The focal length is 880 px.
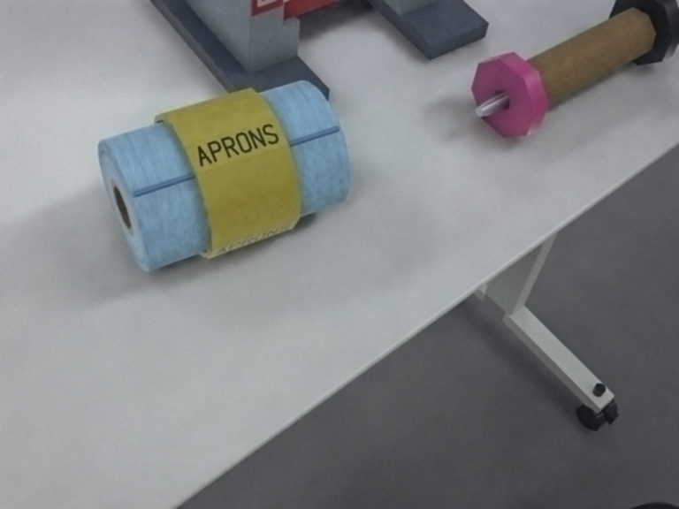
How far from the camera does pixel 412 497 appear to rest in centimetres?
121.8

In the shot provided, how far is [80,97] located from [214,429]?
23.3 cm

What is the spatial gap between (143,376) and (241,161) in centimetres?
11.3

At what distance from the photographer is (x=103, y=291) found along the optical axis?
44.8 cm

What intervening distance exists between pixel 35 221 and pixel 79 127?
0.071m

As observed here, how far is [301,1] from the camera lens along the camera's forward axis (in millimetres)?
521

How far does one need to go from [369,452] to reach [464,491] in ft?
0.468

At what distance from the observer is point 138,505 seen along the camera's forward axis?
38.4 centimetres

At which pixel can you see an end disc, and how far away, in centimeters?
(496, 70), 51.6 centimeters

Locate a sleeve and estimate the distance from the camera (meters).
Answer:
[240, 192], 0.418 meters

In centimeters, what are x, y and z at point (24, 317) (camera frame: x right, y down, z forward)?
(-15.5, 3.1, 43.5)

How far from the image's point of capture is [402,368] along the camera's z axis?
4.395ft

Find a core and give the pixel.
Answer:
[568,72]

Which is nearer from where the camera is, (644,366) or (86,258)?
(86,258)

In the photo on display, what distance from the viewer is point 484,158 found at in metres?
0.528

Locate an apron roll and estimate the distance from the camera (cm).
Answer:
[169, 202], 40.9 cm

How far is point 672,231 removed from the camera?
1.548 meters

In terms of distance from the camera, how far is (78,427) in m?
0.403

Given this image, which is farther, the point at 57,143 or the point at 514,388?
the point at 514,388

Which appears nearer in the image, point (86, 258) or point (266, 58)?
point (86, 258)

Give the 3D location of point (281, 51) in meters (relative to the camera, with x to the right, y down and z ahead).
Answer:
(-0.035, -0.123, 0.535)
